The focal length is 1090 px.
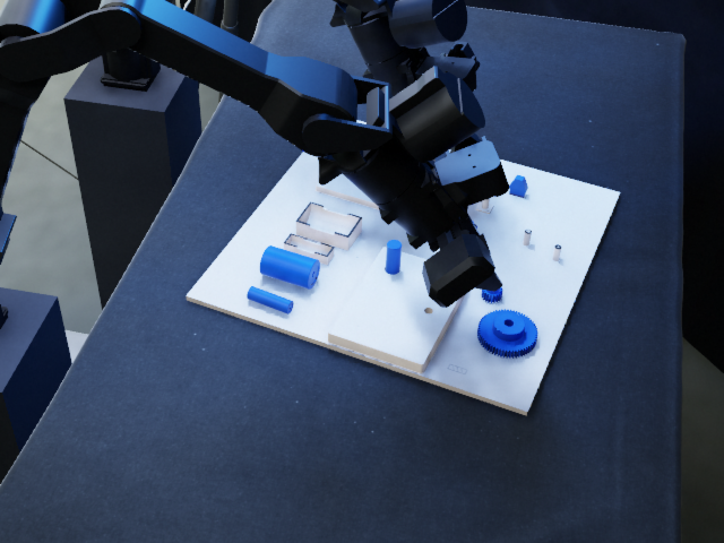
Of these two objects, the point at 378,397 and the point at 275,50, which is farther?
the point at 275,50

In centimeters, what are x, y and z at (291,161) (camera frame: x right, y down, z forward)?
(-8.9, -13.8, 136.4)

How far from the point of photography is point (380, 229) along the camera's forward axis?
1.262 meters

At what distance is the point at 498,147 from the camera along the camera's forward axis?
1.399 metres

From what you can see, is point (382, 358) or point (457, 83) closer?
point (457, 83)

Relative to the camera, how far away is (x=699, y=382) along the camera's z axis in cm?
211.5

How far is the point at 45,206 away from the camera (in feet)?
8.034

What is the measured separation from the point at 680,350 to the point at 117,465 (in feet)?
1.913

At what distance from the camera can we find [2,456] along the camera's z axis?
114.8 centimetres

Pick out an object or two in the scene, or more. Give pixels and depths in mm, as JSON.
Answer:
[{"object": "blue upright cylinder", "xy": [390, 268], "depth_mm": 1180}, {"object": "large blue cylinder", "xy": [292, 264], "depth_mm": 1167}, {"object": "thin blue rod", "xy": [253, 293], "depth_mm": 1157}]

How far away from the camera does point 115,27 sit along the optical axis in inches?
33.95

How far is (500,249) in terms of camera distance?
1242mm

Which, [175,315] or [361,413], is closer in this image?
[361,413]

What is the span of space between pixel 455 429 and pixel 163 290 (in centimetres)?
35.8

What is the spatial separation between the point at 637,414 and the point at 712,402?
108.9 cm

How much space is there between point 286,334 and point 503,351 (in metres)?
0.226

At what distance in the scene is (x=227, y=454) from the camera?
1.023 metres

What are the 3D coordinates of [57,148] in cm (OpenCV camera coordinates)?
(-73.0, -29.4, 260.9)
